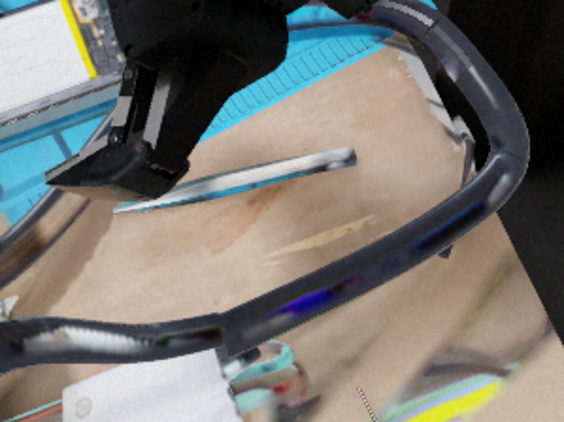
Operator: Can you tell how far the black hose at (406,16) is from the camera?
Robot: Approximately 660mm.
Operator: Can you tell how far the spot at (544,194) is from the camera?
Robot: Approximately 1204mm.
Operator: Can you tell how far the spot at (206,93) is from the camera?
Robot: Approximately 415mm.
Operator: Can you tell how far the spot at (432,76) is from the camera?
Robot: Approximately 1275mm.
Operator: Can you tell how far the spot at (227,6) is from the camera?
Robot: Approximately 405mm.
